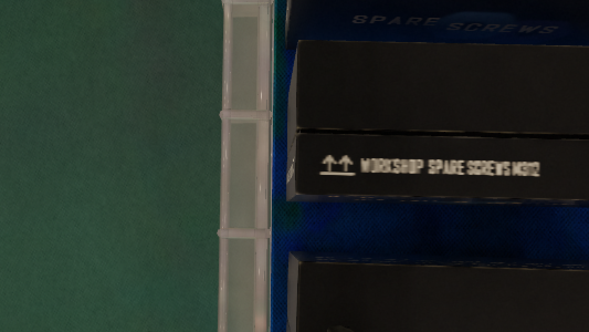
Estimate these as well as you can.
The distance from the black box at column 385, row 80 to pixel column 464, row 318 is 0.082 metres.
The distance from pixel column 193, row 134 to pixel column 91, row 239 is 0.074 metres.
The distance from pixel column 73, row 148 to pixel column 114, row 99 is 0.033 metres.
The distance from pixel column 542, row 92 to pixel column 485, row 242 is 0.103 metres.
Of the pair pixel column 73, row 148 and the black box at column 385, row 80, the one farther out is pixel column 73, row 148.
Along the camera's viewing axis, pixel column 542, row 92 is 0.213 metres out.
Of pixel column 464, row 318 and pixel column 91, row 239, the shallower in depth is pixel column 464, row 318.
